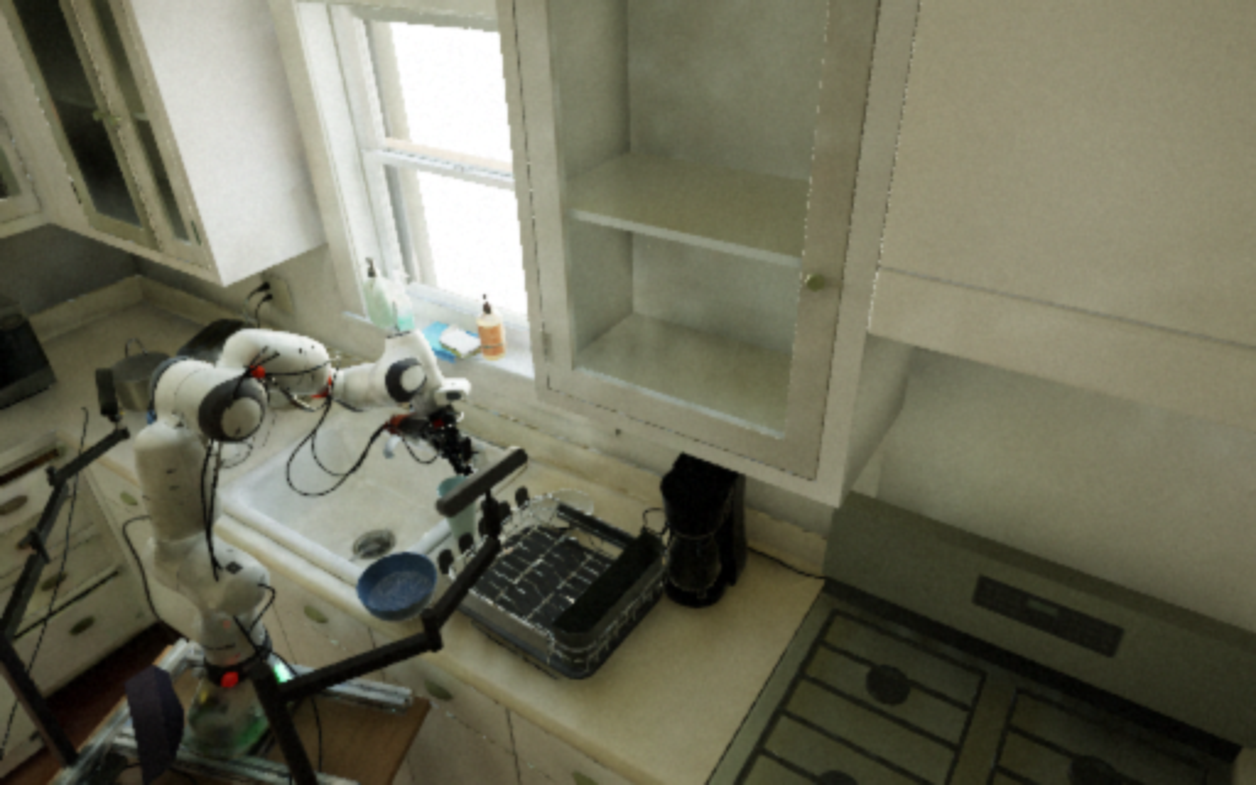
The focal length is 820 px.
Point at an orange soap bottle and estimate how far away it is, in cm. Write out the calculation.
Position in the image: (494, 325)
Endpoints: (488, 314), (496, 360)
Size in the image = sqrt((496 - 488)^2 + (360 - 314)^2) = 47 px
Actual size ≈ 12.5 cm
Distance from the camera = focal length * actual size / size in the image = 820 * 12.5 / 47 = 218.1 cm
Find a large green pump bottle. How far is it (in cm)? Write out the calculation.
Position in the image: (383, 295)
Endpoints: (374, 277), (387, 328)
Size in the image = sqrt((387 - 374)^2 + (328 - 277)^2) = 53 px
Actual size ≈ 14.4 cm
Distance from the camera = focal length * actual size / size in the image = 820 * 14.4 / 53 = 222.8 cm
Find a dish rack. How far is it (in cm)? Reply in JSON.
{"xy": [597, 526], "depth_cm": 183.6}
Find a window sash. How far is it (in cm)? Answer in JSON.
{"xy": [371, 170], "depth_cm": 216.6}
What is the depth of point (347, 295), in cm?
234.4
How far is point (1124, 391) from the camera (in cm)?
97.7
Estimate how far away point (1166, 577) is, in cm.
141.9
